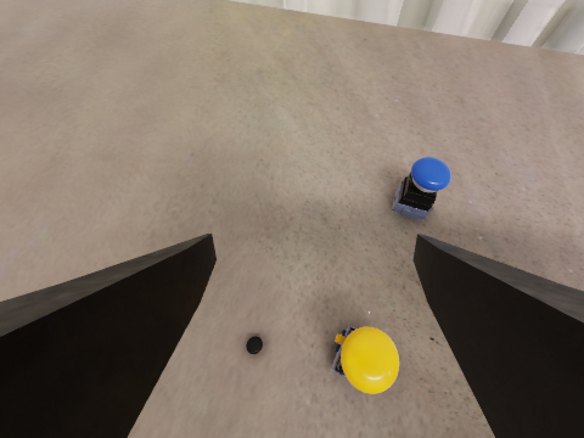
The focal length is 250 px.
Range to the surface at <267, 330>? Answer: 23.9 centimetres
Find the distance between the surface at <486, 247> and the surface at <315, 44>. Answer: 45.3 centimetres
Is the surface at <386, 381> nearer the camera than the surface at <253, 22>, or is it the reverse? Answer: the surface at <386, 381>
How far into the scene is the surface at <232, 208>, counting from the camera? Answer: 30.4 centimetres
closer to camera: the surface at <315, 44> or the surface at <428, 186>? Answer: the surface at <428, 186>
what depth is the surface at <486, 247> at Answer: 26.2 centimetres
